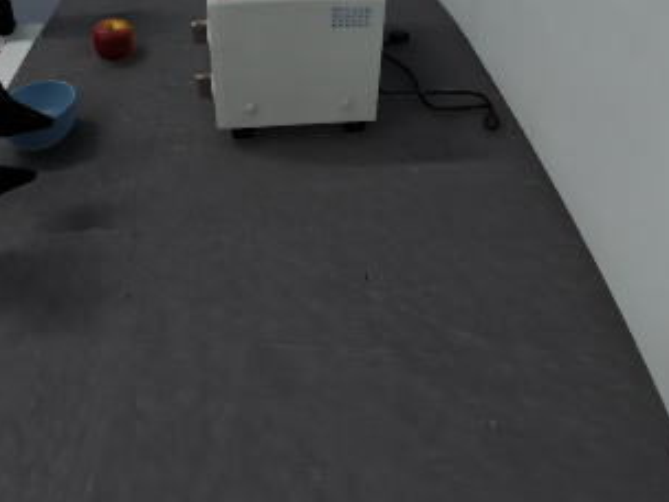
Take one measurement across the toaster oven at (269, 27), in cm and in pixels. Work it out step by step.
Real size ≈ 22.2 cm
Edge pixels: (192, 27), (382, 27)
Size in pixels = 382 − 192 = 190 px
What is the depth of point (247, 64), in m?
0.709
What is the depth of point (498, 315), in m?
0.610
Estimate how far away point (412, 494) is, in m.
0.474
